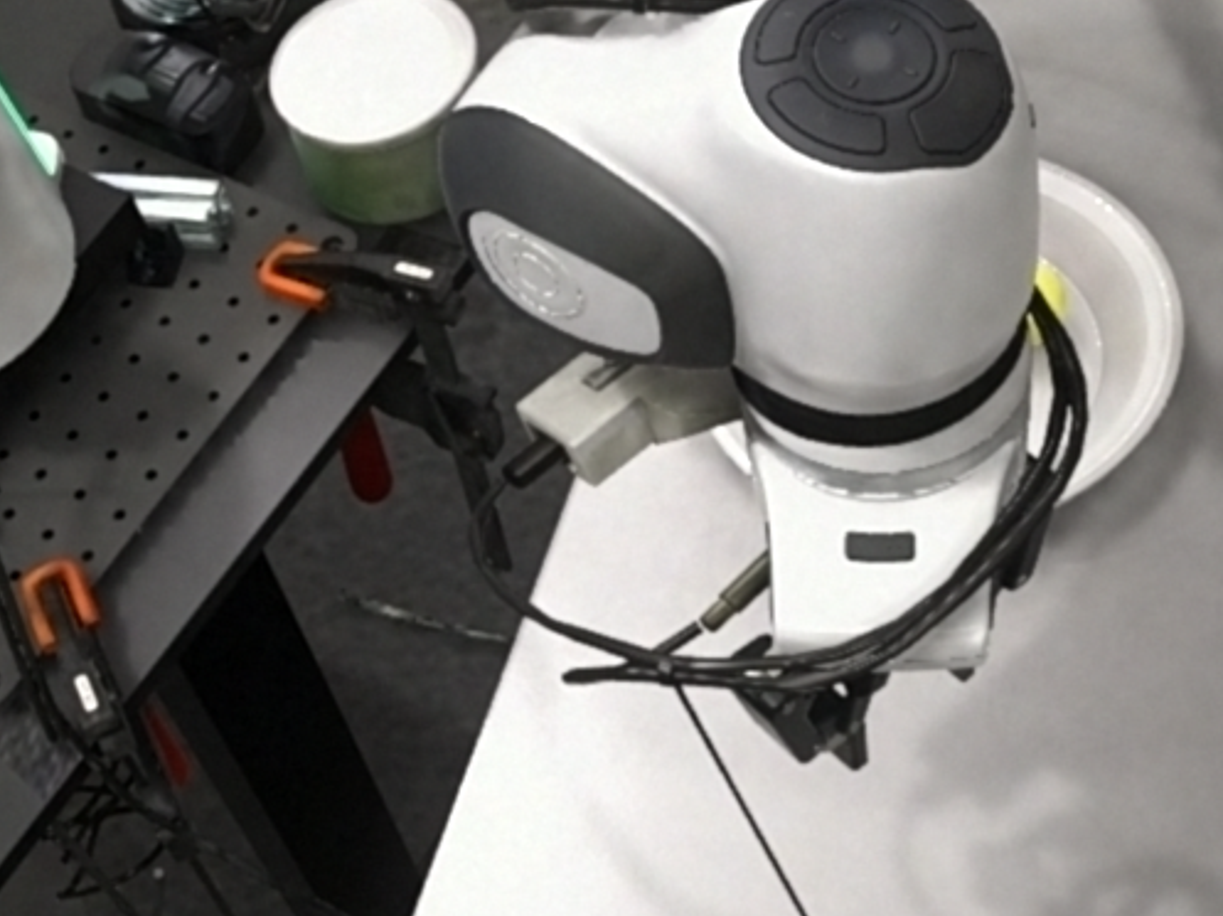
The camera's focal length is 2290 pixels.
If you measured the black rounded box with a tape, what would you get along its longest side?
The estimated length of the black rounded box is 110 mm.

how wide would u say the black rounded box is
The black rounded box is roughly 57 mm across.

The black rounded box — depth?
The black rounded box appears at a camera distance of 1193 mm.

